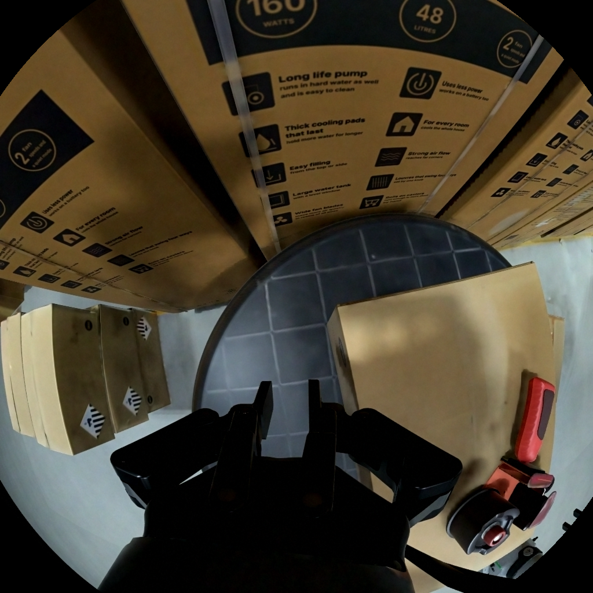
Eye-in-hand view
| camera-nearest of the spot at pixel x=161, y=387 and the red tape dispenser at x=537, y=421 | The red tape dispenser at x=537, y=421. |
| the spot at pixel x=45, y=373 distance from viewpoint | 18.4 inches. |
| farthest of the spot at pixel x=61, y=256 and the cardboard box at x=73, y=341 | The cardboard box at x=73, y=341. |
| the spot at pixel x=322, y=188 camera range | 14.6 inches. |
